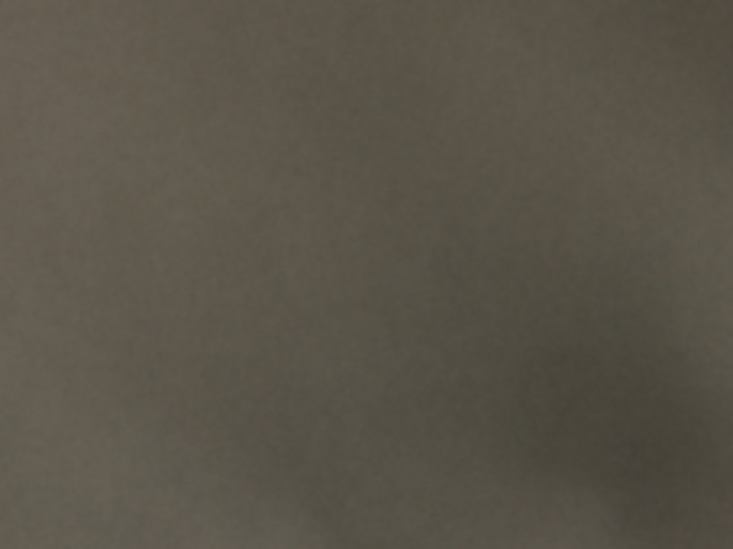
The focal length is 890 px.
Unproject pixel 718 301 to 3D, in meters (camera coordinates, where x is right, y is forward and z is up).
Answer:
(0.116, 0.276, -0.009)

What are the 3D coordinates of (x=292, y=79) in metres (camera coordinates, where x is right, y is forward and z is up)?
(-0.021, 0.322, 0.065)

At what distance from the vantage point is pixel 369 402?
0.299m

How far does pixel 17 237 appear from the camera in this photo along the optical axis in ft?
1.098

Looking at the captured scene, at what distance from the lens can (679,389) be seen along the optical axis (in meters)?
0.275

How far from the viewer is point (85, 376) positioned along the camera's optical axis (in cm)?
32.2

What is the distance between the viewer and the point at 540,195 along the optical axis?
0.296m

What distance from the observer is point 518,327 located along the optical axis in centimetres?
29.1

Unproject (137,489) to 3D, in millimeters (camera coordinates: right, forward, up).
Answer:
(-70, 312, -71)

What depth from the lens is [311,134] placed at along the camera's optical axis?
31.7cm

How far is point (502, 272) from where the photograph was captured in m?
0.295

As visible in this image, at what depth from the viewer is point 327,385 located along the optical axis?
0.993 feet
